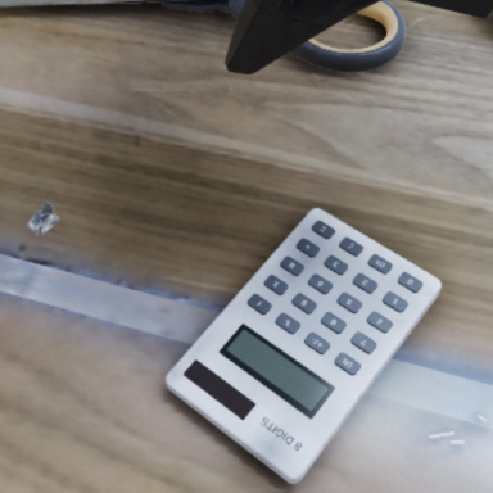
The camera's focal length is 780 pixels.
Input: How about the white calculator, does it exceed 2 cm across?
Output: Yep
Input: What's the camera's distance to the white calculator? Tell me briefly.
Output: It's 26.0 cm away.
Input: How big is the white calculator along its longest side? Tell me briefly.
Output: close to 8.6 cm
